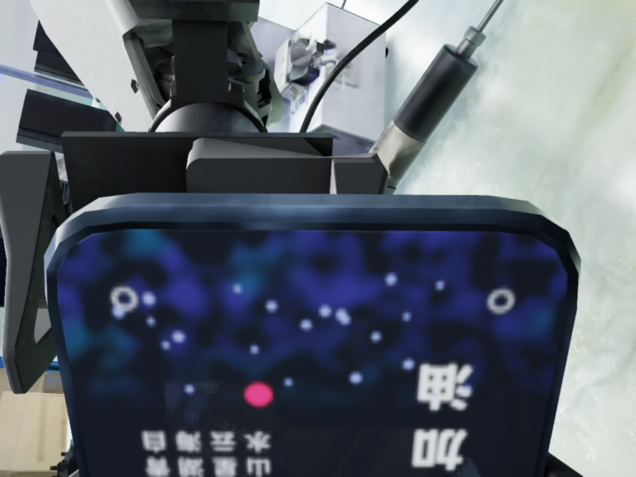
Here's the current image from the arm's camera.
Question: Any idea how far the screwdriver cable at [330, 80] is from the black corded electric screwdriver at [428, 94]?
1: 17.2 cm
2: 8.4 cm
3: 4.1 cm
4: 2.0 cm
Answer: 2: 8.4 cm

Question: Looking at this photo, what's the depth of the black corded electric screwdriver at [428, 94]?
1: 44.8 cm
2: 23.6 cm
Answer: 1: 44.8 cm

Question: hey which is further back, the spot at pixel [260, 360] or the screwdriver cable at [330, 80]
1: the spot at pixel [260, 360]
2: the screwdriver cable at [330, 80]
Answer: 2: the screwdriver cable at [330, 80]

